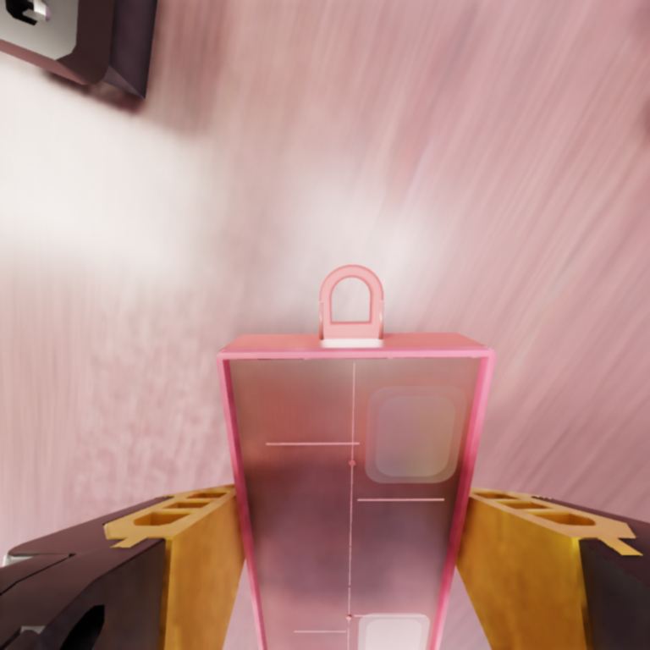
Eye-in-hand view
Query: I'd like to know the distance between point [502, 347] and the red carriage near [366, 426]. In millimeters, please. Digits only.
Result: 111
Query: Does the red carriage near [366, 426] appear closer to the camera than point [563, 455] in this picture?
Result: Yes
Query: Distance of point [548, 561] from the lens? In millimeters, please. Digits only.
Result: 43
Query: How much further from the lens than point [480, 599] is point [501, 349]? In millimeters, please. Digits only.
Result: 59
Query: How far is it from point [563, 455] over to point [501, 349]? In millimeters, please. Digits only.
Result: 93
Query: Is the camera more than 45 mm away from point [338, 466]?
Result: Yes
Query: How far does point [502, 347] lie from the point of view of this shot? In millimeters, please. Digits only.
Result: 122
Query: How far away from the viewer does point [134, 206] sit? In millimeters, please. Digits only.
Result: 108
